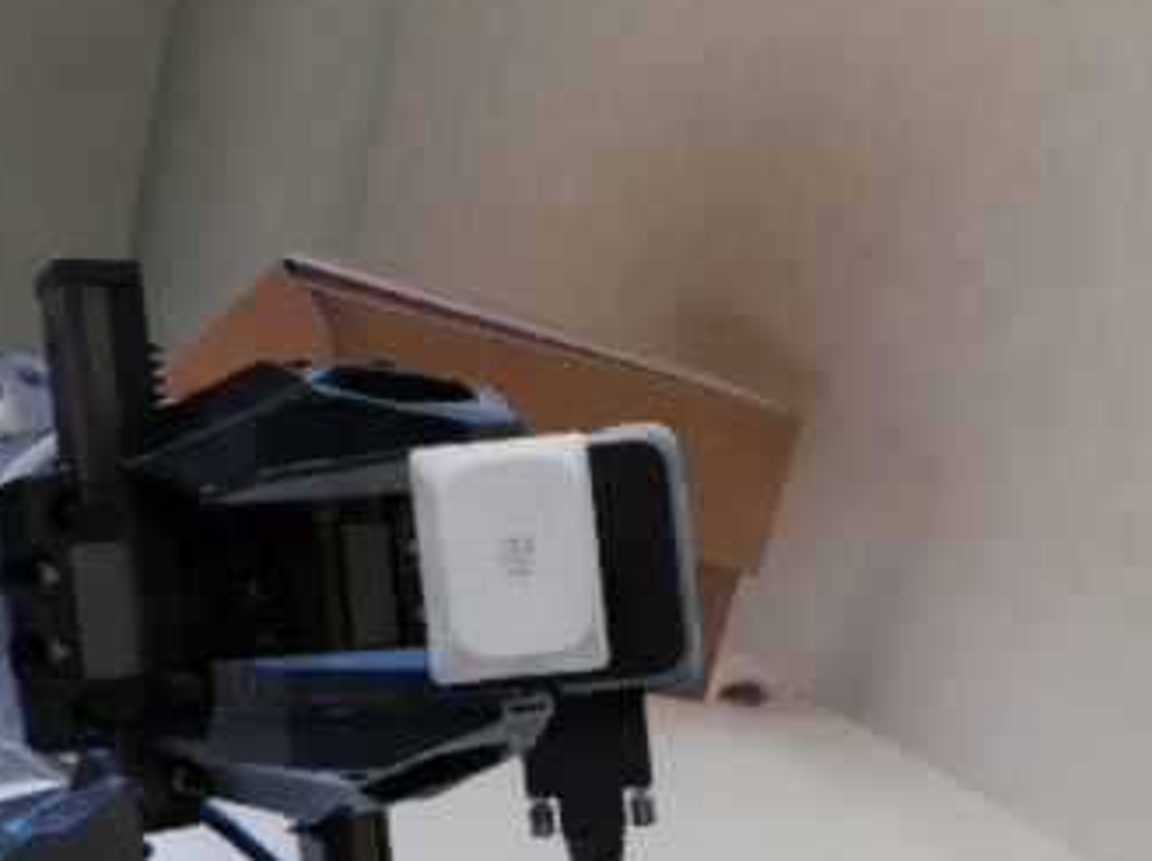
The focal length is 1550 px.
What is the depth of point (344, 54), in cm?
177.2
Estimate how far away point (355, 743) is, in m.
0.165
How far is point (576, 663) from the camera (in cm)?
15.1
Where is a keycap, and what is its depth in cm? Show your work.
Pixel: (523, 582)
Opposite edges: (496, 441), (520, 675)
Size in the image = √((520 - 496)² + (675 - 441)²) = 235 px
Actual size ≈ 2.3 cm
Depth = focal length × actual size / size in the image = 1550 × 2.3 / 235 = 15.2 cm
